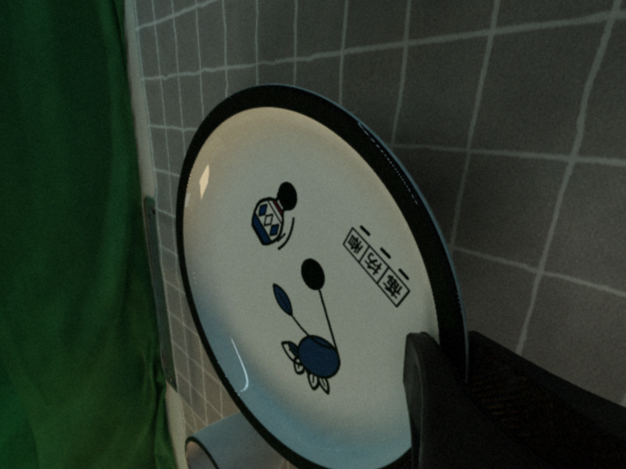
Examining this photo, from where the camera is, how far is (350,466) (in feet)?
0.491

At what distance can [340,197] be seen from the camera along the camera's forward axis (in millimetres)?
140

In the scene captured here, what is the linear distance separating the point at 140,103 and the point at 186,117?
4.21 inches

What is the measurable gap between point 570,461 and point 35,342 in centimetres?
51.4

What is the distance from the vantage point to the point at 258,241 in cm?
18.8

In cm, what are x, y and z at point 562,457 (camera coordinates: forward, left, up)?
(6.9, -5.1, -4.6)

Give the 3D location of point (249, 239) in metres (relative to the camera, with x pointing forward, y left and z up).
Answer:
(0.193, 0.037, -0.003)

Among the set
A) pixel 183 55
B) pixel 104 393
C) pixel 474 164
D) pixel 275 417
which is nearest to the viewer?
pixel 474 164

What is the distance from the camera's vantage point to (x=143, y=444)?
0.554 m

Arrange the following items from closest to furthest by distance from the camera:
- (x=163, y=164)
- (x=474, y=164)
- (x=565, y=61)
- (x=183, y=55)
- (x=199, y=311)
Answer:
(x=565, y=61) → (x=474, y=164) → (x=199, y=311) → (x=183, y=55) → (x=163, y=164)

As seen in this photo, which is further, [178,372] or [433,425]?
[178,372]

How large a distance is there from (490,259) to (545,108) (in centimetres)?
6.7

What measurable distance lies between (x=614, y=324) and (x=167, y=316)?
0.462m

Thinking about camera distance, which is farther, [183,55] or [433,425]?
[183,55]

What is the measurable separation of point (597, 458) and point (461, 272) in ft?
0.373

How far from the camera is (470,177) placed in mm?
158

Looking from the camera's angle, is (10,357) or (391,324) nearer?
(391,324)

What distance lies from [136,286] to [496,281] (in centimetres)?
44.9

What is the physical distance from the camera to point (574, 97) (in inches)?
5.04

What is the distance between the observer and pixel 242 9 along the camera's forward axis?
0.238 meters

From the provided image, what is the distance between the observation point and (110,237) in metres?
0.416

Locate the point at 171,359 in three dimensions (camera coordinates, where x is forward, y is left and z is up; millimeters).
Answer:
(484, 206, -183)

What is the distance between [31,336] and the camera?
39.3 centimetres
